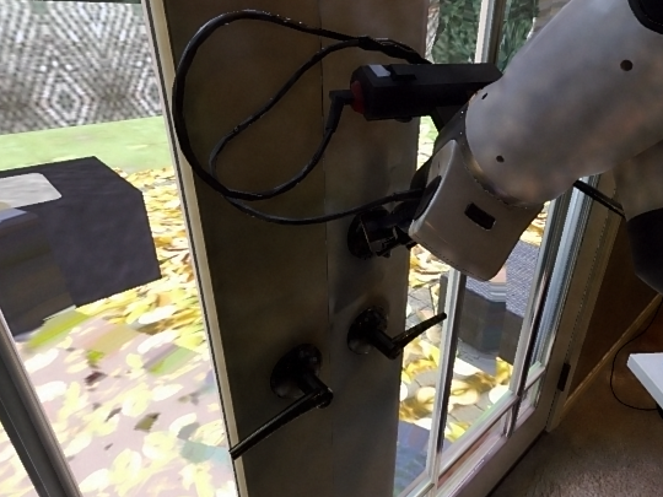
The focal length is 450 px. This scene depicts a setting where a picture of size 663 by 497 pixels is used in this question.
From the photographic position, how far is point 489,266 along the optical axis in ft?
0.917

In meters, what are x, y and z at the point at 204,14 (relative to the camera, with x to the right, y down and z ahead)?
(-0.084, -0.162, 0.323)

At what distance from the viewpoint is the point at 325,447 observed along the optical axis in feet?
2.029

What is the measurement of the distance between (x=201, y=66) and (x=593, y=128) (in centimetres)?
26.5

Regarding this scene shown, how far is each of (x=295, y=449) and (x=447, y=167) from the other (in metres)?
0.439

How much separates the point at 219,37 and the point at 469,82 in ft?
0.621

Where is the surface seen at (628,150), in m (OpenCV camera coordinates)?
(0.151, -0.050, 0.208)

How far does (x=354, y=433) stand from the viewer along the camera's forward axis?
65.3 cm

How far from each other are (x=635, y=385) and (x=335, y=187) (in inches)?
69.31

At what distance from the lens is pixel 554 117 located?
0.211 meters

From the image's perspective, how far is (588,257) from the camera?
1101 millimetres

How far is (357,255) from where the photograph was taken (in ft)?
1.640

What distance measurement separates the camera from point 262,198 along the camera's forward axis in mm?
295

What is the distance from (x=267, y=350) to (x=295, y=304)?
0.055 m

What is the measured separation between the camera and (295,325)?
0.493m

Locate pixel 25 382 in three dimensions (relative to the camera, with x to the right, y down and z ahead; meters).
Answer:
(-0.213, 0.095, 0.353)

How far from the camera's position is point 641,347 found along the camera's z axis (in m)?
1.796
